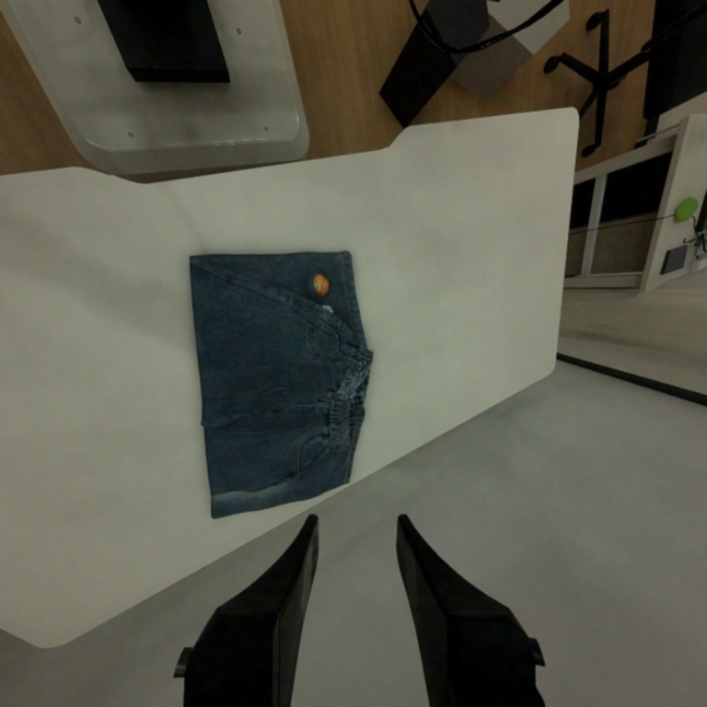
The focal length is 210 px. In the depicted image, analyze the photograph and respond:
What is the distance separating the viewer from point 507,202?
16.41 inches

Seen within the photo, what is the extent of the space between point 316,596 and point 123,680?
307 mm

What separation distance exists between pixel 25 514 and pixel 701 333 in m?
1.70

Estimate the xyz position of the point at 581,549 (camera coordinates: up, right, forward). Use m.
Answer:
(-0.301, 0.351, 0.328)

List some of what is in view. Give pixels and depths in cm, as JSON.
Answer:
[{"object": "blue denim pants", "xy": [302, 314], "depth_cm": 30.9}]

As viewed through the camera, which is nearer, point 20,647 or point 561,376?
point 20,647

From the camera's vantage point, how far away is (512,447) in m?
0.50

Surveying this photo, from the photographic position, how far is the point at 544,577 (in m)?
0.31

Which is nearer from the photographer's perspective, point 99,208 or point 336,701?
point 99,208

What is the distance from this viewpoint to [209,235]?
0.27 metres

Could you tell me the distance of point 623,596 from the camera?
280 millimetres

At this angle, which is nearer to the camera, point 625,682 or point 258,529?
point 625,682

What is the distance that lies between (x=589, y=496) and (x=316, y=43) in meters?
1.59

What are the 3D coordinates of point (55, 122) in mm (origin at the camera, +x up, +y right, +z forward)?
(701, -906, 648)

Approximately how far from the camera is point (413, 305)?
0.41m

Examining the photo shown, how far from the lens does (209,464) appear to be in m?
0.33

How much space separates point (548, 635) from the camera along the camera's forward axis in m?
0.27

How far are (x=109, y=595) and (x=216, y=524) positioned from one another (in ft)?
0.61
